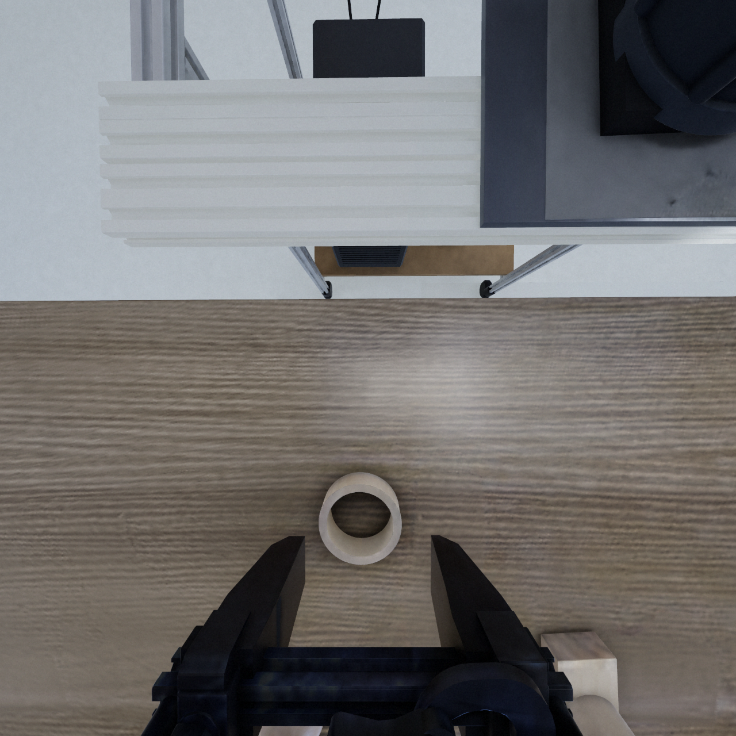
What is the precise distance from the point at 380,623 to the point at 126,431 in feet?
0.585

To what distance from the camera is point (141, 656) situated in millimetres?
157

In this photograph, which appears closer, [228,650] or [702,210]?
[228,650]

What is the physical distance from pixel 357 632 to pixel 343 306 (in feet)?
0.600

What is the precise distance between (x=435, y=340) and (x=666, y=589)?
18.7 centimetres

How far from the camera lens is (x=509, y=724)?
0.060 metres

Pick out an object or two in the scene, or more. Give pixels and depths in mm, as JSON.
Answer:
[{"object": "ring", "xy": [340, 543], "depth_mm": 143}]

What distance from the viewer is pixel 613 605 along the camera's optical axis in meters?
0.153

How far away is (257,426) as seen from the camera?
0.153m

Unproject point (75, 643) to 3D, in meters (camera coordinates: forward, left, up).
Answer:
(0.157, 0.167, -0.157)

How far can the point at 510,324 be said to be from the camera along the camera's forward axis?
0.492 ft

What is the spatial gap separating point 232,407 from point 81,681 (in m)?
0.180

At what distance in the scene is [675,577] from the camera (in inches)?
5.98

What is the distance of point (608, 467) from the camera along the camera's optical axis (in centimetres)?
15.1

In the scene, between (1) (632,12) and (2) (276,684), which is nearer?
(2) (276,684)

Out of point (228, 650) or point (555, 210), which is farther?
point (555, 210)

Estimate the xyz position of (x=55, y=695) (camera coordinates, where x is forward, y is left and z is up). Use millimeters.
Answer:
(158, 179, -188)

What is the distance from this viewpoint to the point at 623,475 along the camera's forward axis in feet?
0.496
